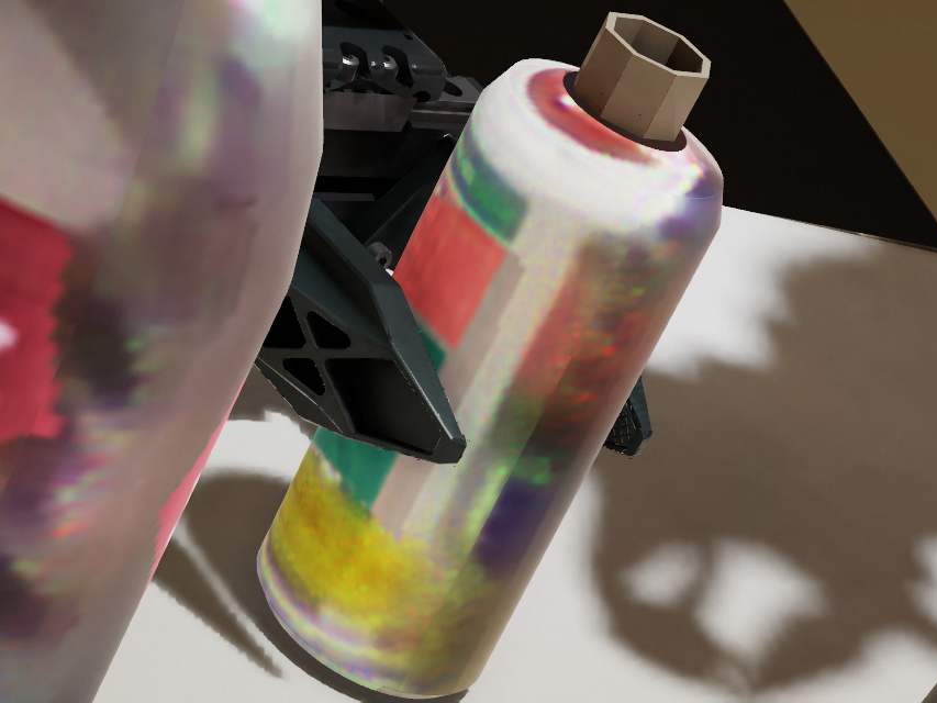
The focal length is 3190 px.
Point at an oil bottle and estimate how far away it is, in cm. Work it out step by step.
Location: (531, 243)
Opposite edges: (342, 675), (666, 27)
Size in the image = √((666 - 342)² + (675 - 27)²) = 724 px
Physical size ≈ 12.6 cm
Distance from the camera = focal length · physical size / size in the image = 3190 · 12.6 / 724 = 55.5 cm
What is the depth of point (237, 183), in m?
0.371
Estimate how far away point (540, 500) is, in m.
0.545
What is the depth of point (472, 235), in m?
0.527
